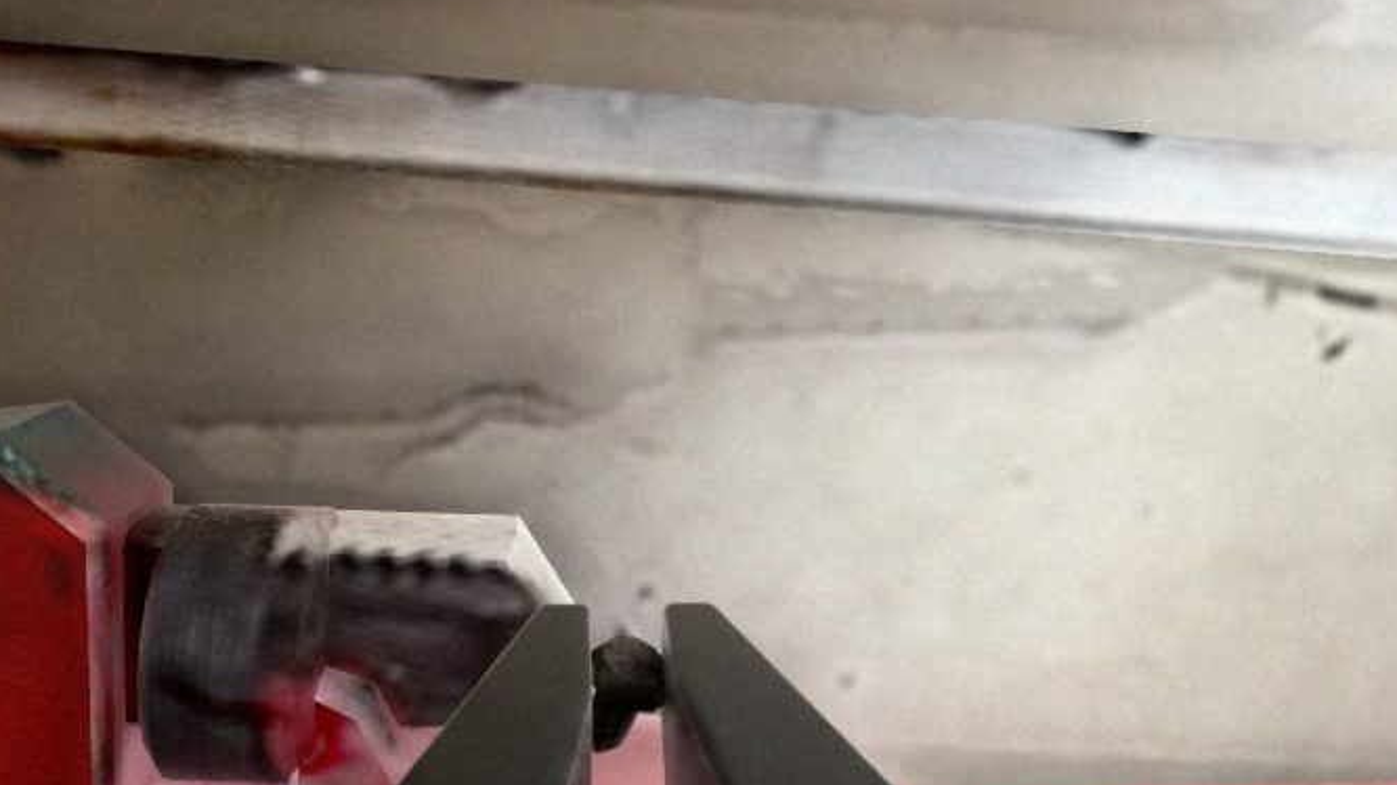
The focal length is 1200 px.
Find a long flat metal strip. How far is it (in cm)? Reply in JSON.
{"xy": [754, 137], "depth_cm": 14.2}
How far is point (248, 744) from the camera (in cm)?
12.0
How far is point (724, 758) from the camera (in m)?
0.073
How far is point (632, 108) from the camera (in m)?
0.142
